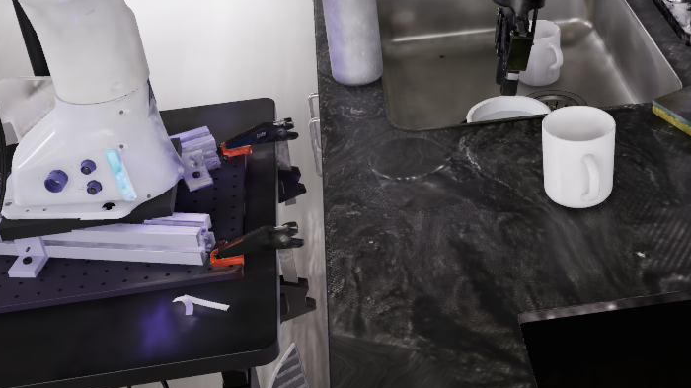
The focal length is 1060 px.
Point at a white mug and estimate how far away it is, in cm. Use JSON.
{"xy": [577, 164], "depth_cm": 112.0}
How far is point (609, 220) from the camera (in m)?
1.139
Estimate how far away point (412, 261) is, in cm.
109.8
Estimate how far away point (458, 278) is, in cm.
106.9
